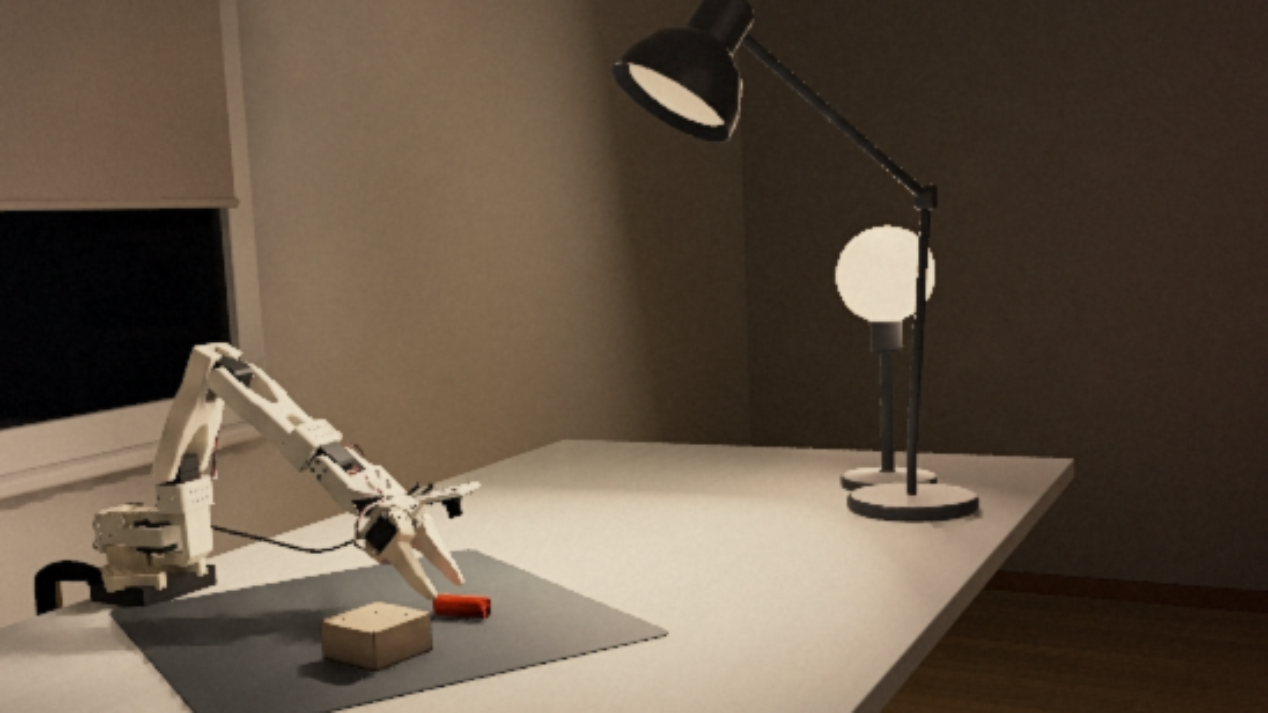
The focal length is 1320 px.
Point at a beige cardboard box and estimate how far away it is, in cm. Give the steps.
Location: (401, 633)
Edge pixels: (323, 655), (430, 619)
Apparent size = √((430 − 323)² + (655 − 619)²) = 113 px
True size ≈ 9.4 cm
Depth = focal length × true size / apparent size = 1320 × 9.4 / 113 = 109.8 cm
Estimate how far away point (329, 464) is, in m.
1.224
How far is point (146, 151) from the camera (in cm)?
197.9
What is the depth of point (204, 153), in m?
2.084
